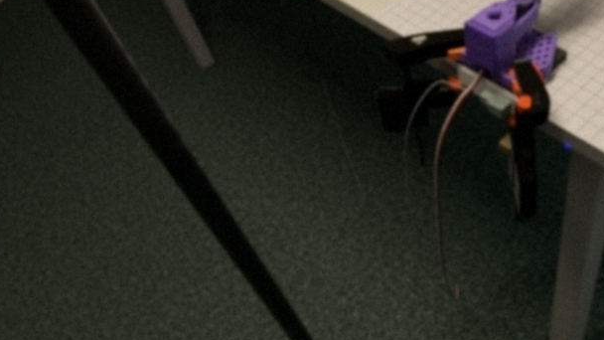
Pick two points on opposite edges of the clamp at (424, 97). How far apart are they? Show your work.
True span ≈ 10.2 cm
Endpoints: (375, 98), (455, 97)
Span in pixels = √((455 − 375)² + (98 − 97)²) = 80 px
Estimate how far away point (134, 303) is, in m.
1.540
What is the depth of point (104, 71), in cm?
36.3
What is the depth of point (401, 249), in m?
1.476
